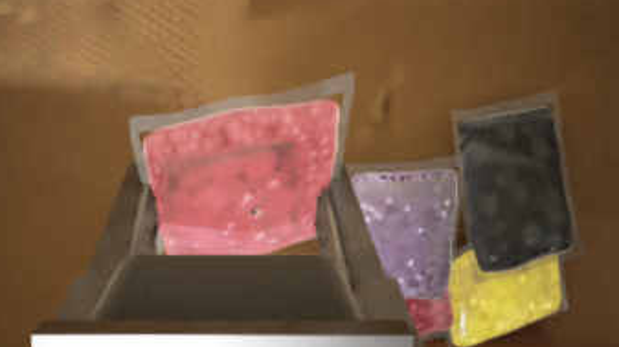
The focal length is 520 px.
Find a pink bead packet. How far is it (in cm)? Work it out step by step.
Pixel: (283, 153)
Edge pixels: (154, 194), (343, 155)
Size in pixels = sqrt((343 - 154)**2 + (194 - 155)**2) = 193 px
Real size ~ 4.5 cm
Distance = focal length * real size / size in pixels = 520 * 4.5 / 193 = 12.1 cm
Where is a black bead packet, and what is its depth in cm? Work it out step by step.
Pixel: (500, 217)
Edge pixels: (501, 101), (528, 269)
Size in pixels = sqrt((528 - 501)**2 + (269 - 101)**2) = 170 px
Real size ~ 6.9 cm
Distance = focal length * real size / size in pixels = 520 * 6.9 / 170 = 21.1 cm
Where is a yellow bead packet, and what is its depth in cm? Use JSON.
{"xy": [535, 300], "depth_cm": 21.2}
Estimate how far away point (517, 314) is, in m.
0.212
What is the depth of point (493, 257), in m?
0.203
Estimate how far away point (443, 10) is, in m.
0.225
